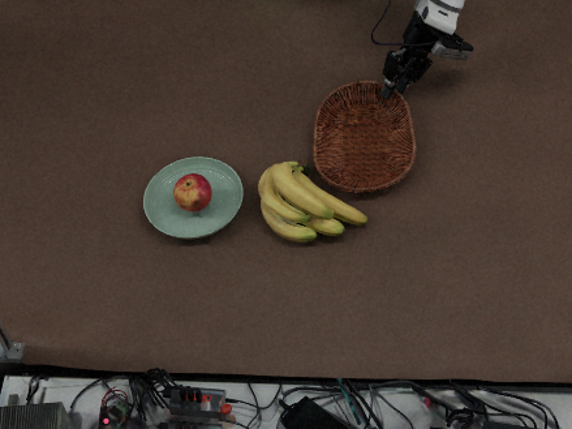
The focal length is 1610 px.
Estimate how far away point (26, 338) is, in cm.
302.5
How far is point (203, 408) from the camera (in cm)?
289.5
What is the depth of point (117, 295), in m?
3.086
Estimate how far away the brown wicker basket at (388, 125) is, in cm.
323.6
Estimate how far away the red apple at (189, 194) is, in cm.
317.8
